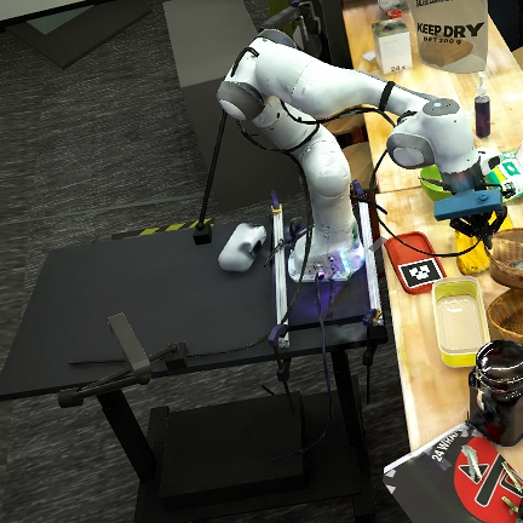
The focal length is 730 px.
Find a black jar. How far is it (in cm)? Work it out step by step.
Pixel: (495, 386)
Opposite edges: (503, 338), (503, 446)
Size in the image = 446 - 338 = 108 px
Real size ~ 21.5 cm
Distance = focal length * real size / size in the image = 730 * 21.5 / 108 = 145.3 cm
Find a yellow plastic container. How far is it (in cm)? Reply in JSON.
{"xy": [461, 312], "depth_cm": 175.9}
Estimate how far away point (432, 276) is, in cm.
186.8
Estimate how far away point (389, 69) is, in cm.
276.3
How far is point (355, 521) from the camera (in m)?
2.431
